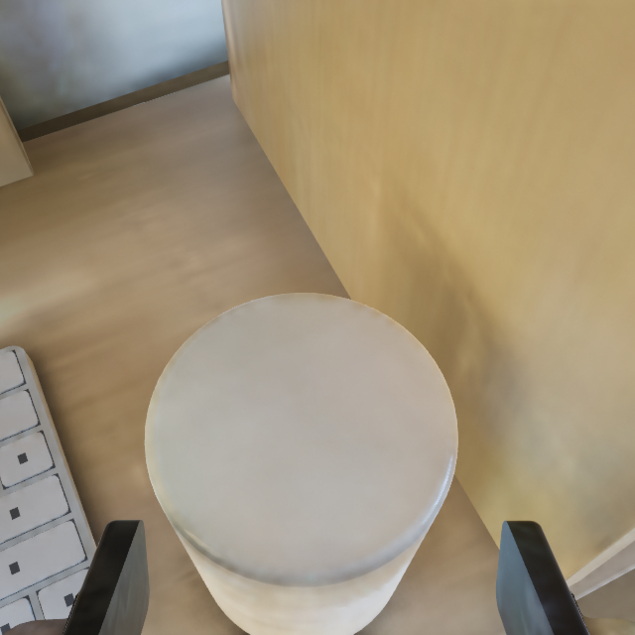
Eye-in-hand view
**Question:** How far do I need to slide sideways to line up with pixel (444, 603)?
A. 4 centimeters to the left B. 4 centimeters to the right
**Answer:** B. 4 centimeters to the right

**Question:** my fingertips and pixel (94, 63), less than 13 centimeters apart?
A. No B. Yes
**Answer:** A. No

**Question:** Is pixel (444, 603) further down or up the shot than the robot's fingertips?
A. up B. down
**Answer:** B. down

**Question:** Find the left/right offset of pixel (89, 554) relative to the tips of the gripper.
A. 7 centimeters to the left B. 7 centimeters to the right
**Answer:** A. 7 centimeters to the left

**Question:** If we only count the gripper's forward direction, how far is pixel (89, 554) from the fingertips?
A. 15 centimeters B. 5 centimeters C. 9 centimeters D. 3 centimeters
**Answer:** B. 5 centimeters

